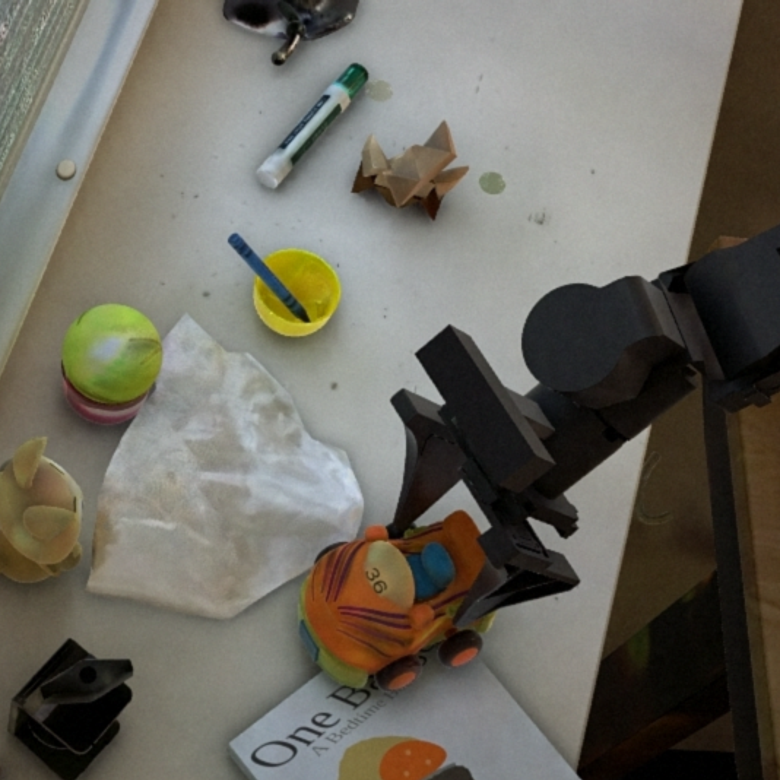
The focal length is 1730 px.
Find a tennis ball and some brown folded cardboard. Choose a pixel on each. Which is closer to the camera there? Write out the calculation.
Tennis ball: pixel (123, 360), depth: about 104.6 cm
Brown folded cardboard: pixel (414, 176), depth: about 116.6 cm
Compare the depths: 104.6 < 116.6
Closer: tennis ball
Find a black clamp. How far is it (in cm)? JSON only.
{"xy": [85, 688], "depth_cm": 91.2}
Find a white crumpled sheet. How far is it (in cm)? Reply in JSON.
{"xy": [244, 452], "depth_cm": 110.3}
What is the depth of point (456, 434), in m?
0.96
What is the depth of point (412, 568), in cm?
105.7
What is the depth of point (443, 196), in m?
1.22
